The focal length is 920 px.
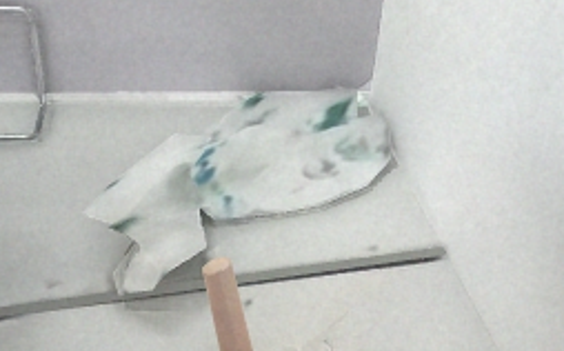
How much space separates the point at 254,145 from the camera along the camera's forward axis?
1.981 ft

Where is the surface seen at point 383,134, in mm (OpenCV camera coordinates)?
(70, -28, 635)

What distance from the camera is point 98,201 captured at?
0.521 meters

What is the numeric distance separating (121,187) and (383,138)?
191 millimetres

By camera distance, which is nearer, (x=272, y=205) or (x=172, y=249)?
(x=172, y=249)

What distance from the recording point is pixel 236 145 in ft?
1.959

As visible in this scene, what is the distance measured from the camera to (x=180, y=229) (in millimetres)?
546

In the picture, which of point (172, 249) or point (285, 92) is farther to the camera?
point (285, 92)

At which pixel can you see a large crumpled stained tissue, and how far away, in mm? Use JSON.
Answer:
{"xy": [265, 147], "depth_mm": 606}

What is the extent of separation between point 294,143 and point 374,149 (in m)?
0.055

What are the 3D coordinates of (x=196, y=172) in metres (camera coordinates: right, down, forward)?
(-0.052, -0.002, 0.571)

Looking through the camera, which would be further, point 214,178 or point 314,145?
point 314,145

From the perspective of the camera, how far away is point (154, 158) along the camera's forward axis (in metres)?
0.569

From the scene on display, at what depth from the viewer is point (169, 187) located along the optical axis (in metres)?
0.553

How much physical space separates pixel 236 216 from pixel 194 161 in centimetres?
4.5

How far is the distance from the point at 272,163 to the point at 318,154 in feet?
0.109

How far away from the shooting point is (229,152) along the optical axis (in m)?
0.590

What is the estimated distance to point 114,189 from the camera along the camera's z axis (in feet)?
1.751
